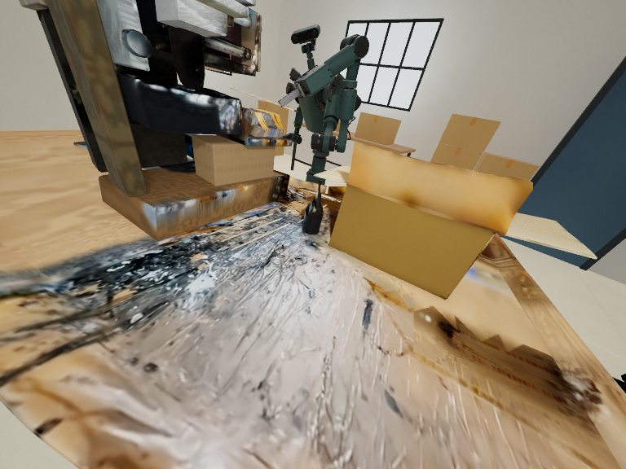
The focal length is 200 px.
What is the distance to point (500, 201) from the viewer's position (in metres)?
0.318

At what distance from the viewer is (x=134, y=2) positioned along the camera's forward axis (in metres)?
0.288

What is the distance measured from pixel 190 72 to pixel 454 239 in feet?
1.956

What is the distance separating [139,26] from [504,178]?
1.910 feet

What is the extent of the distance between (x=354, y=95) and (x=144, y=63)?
0.587 meters

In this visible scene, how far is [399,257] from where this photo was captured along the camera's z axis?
0.454 metres

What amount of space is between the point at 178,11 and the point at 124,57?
0.114 meters

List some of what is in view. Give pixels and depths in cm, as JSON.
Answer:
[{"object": "black bottle", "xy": [310, 219], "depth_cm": 53.4}]

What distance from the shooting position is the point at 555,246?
32.5 cm

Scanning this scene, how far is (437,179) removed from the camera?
1.136ft

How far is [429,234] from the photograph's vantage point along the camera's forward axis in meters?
0.407

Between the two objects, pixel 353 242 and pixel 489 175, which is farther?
pixel 353 242

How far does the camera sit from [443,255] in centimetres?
41.2

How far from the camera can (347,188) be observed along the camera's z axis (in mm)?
467

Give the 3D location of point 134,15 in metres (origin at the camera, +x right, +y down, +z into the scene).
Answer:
(-0.257, -0.317, 0.294)

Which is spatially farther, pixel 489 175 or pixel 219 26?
pixel 219 26

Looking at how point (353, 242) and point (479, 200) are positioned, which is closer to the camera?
point (479, 200)

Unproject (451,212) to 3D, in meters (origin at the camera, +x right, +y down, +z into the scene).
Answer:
(0.251, -0.039, 0.370)
